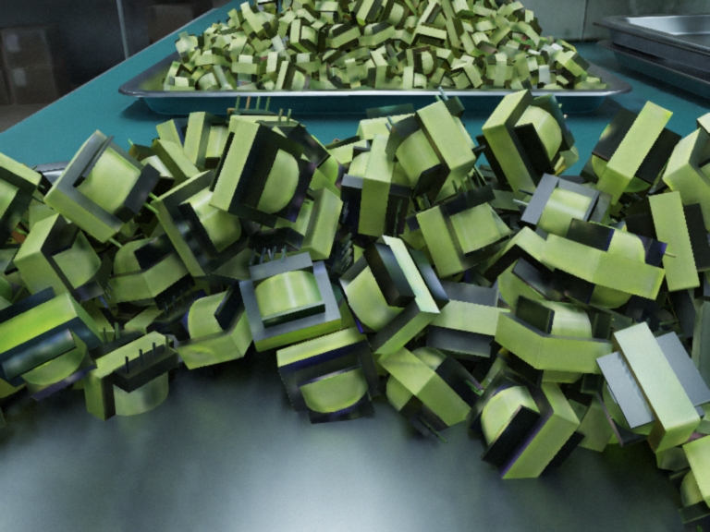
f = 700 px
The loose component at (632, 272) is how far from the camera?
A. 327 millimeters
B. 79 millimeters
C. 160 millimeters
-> C
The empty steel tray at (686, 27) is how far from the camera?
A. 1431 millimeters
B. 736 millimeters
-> B
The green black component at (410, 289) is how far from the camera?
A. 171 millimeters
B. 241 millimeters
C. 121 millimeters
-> A
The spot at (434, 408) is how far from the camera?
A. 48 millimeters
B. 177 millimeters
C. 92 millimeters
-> B
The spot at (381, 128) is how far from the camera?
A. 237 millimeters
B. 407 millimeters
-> A
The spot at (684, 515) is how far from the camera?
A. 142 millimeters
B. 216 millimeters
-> A
